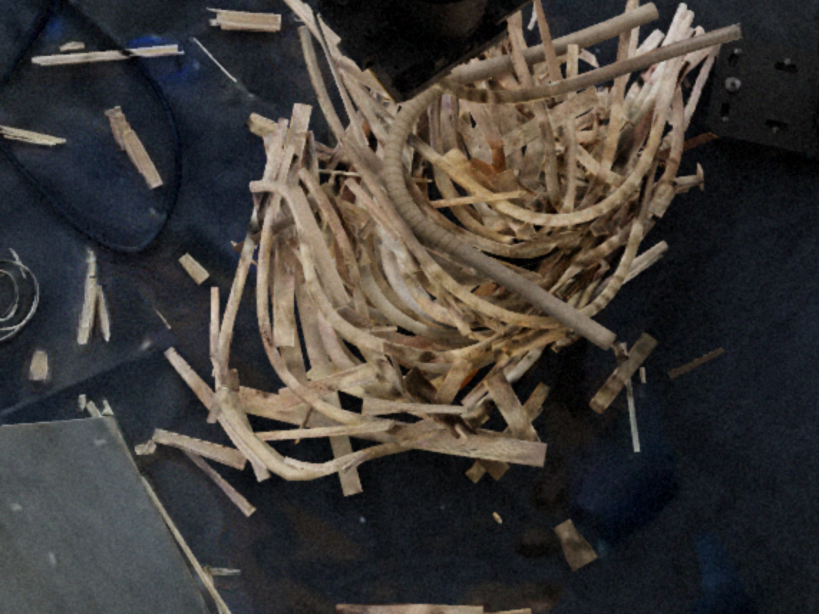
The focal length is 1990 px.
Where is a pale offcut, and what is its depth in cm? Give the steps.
Position in the image: (43, 60)
Opposite edges: (31, 62), (177, 49)
Size in the image = sqrt((177 - 31)^2 + (62 - 49)^2) = 147 px
True size ≈ 9.5 cm
Distance = focal length * true size / size in the image = 1990 * 9.5 / 147 = 128.6 cm
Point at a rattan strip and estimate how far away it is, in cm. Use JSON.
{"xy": [495, 310], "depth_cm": 113.6}
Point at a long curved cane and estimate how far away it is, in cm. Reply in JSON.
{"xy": [535, 93], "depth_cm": 109.1}
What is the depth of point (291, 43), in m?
1.323
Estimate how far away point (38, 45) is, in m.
1.315
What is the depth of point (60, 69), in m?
1.312
